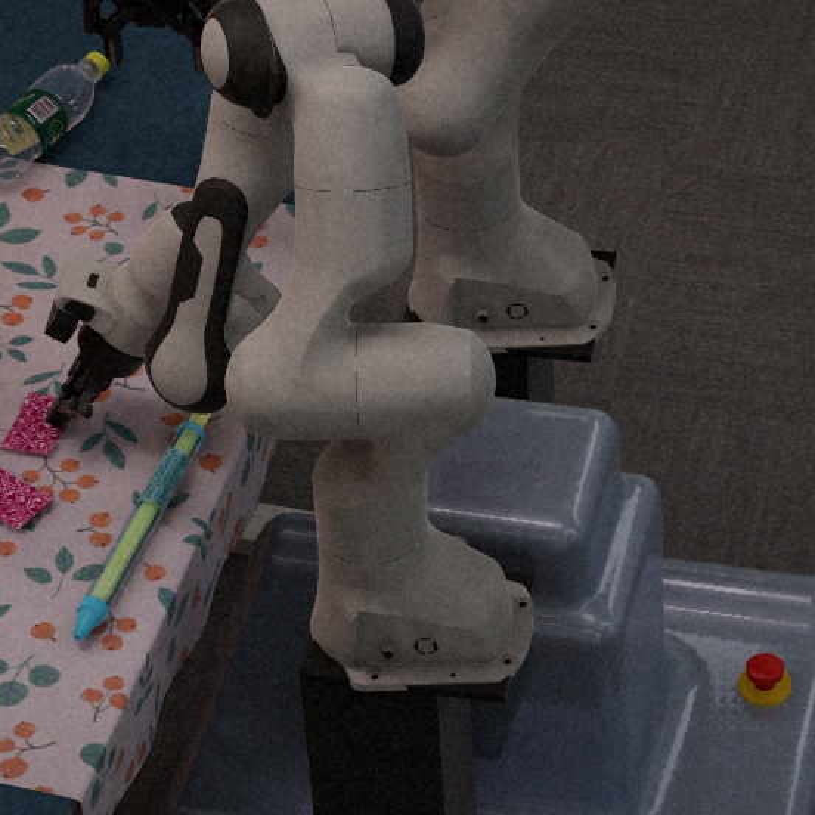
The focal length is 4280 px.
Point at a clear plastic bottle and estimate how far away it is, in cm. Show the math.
Pixel: (55, 117)
Edges: (17, 100), (56, 141)
Size in the image = sqrt((56 - 17)^2 + (141 - 100)^2) = 57 px
Physical size ≈ 6.4 cm
Depth = focal length * physical size / size in the image = 4280 * 6.4 / 57 = 480.6 cm
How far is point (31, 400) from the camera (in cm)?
459.1
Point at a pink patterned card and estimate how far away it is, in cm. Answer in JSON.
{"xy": [31, 418], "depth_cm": 457.4}
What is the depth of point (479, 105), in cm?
433.7
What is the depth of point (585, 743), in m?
4.55
